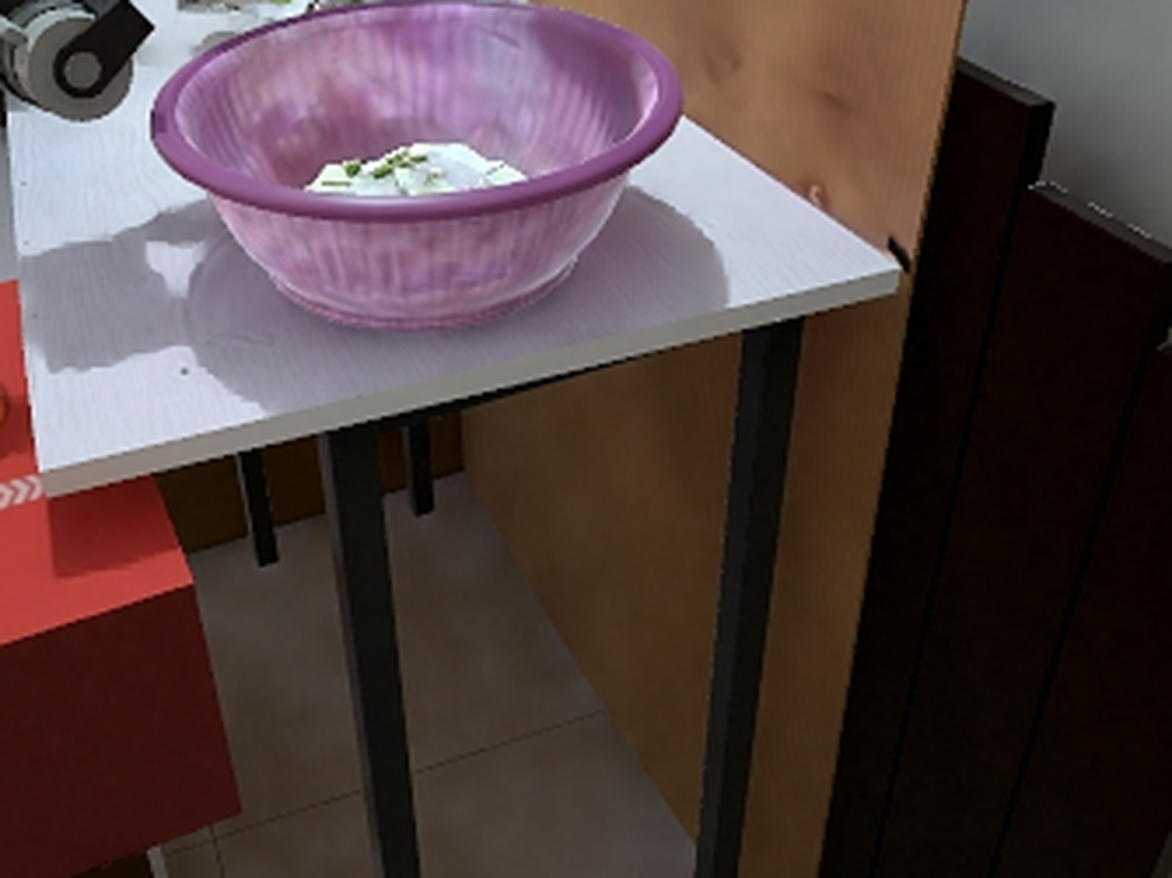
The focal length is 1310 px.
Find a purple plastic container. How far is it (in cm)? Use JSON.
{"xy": [306, 110], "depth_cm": 91.0}
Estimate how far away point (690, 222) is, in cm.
88.1
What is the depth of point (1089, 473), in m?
0.737
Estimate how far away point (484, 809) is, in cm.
146.5
